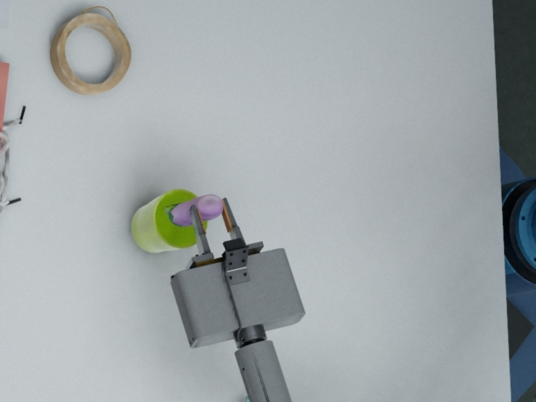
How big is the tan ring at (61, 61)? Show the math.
Physical span ≈ 10.0 cm
Edge pixels: (69, 20), (111, 89)
Span in pixels = √((111 − 69)² + (89 − 20)²) = 81 px
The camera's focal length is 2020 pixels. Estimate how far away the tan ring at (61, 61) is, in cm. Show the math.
Depth = focal length × physical span / span in pixels = 2020 × 10.0 / 81 = 249.4 cm
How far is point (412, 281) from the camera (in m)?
2.69
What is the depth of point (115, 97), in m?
2.56
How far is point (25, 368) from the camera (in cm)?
245.8
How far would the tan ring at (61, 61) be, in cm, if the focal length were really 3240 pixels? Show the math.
Depth = focal length × physical span / span in pixels = 3240 × 10.0 / 81 = 400.0 cm
